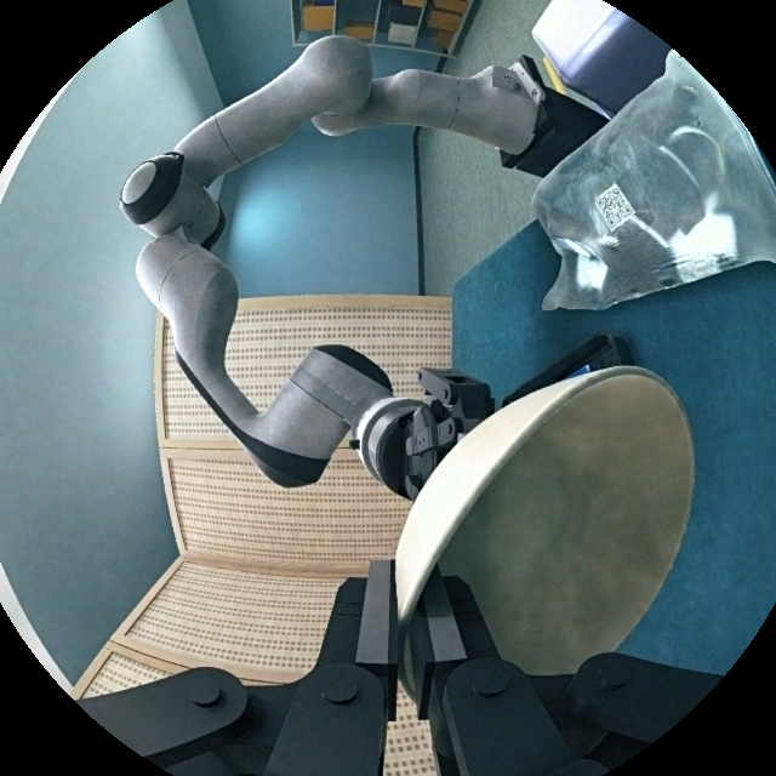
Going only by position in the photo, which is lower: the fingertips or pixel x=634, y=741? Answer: pixel x=634, y=741
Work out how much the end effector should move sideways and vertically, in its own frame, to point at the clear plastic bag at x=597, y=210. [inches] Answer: right 8.1; up 9.1
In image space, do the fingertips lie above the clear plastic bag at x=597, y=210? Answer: no
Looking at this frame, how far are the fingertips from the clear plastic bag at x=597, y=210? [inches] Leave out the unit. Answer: 13.6
